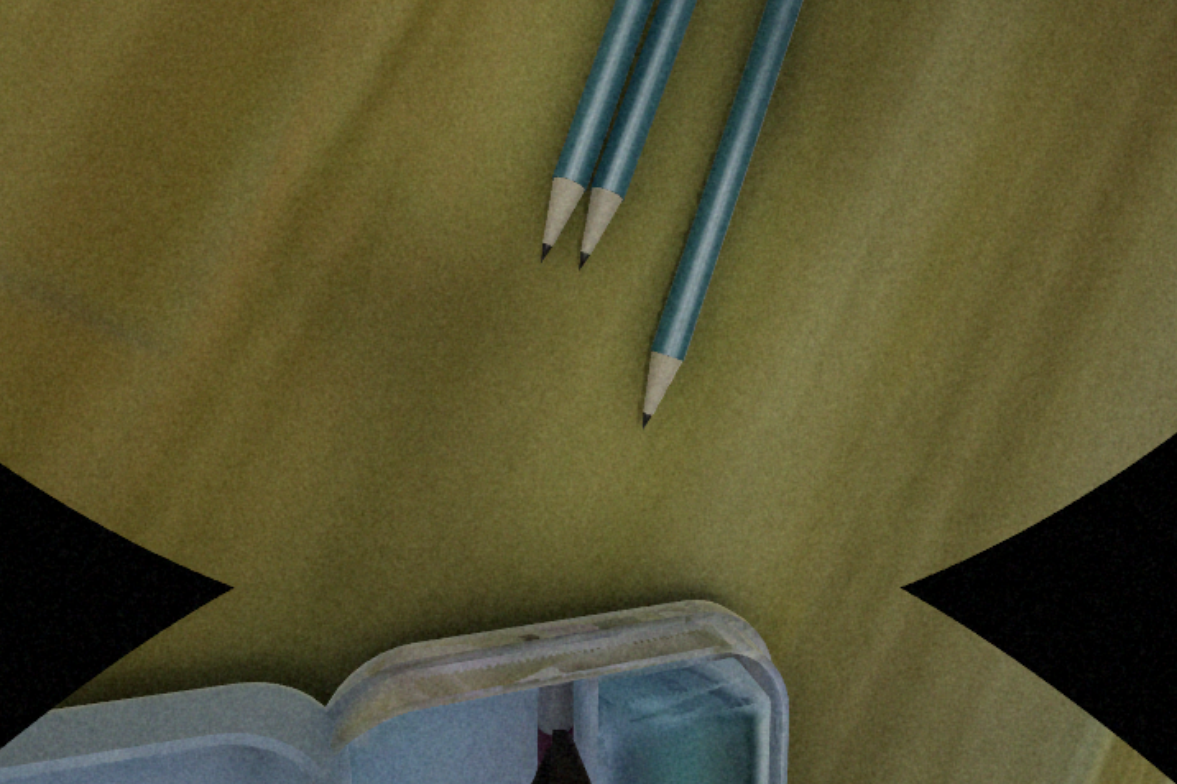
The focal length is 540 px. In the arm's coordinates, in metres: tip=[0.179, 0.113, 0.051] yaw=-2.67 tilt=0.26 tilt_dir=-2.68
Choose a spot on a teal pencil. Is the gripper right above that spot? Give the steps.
Teal pencil: at (641, 97)
Where the gripper would land: (552, 747)
Error right in the picture ≈ 0.020 m
Error up in the picture ≈ 0.129 m
Picture right, in the arm's axes = (cos(yaw), sin(yaw)) = (cos(-2.67), sin(-2.67)) = (-0.891, -0.454)
Picture up, in the arm's axes = (-sin(yaw), cos(yaw)) = (0.454, -0.891)
Move = error right × picture right + error up × picture up = 0.020 × (-0.891, -0.454) + 0.129 × (0.454, -0.891) = (0.041, -0.124) m
Target = tip + move = (0.179, 0.113) + (0.041, -0.124) = (0.220, -0.011) m
Distance to move = √(0.041² + (-0.124)²) = 0.131 m
Lined up (within 0.02 m)? 0.131 ≥ 0.02, so no
